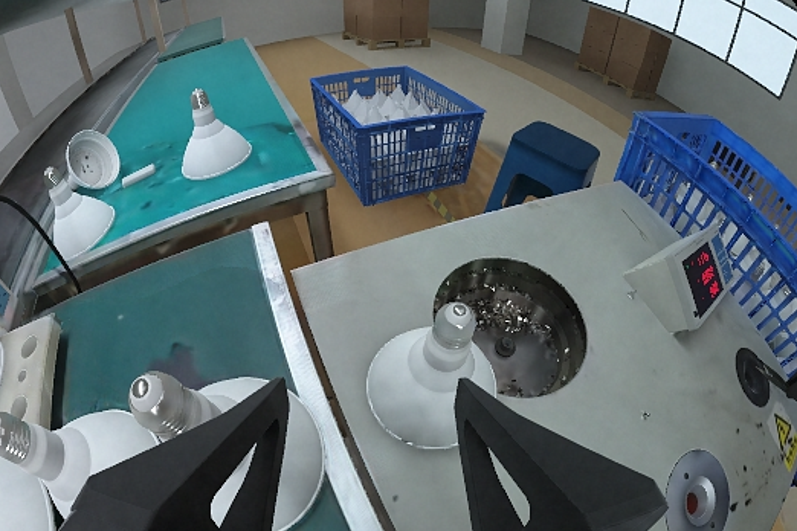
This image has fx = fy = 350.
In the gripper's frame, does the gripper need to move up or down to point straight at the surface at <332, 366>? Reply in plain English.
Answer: It's down in the gripper's frame.
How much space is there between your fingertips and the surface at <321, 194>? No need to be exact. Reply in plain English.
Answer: roughly 40 centimeters
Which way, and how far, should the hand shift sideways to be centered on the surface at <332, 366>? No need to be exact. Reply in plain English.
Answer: 4 centimeters left, roughly.
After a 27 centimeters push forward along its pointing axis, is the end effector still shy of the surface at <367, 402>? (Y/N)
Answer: N.
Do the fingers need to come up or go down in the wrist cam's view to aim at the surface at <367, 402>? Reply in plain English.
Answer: Direction: down.
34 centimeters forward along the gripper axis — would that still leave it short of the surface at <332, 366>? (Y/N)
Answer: N.
